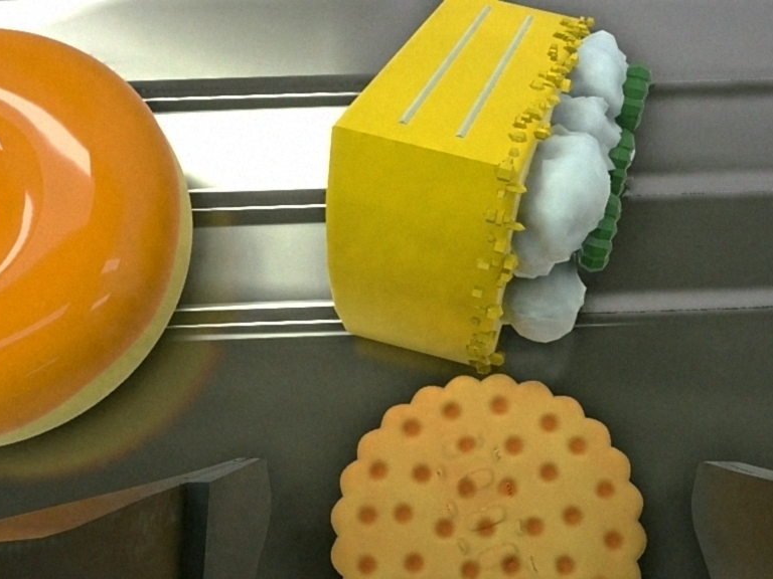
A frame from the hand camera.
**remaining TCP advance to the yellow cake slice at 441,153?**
14 millimetres.

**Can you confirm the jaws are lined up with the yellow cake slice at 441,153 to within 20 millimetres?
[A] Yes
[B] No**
B

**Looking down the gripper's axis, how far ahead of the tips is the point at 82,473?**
10 millimetres.

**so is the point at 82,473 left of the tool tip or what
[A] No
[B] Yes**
B

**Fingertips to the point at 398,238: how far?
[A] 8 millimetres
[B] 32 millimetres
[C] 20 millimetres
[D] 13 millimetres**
B

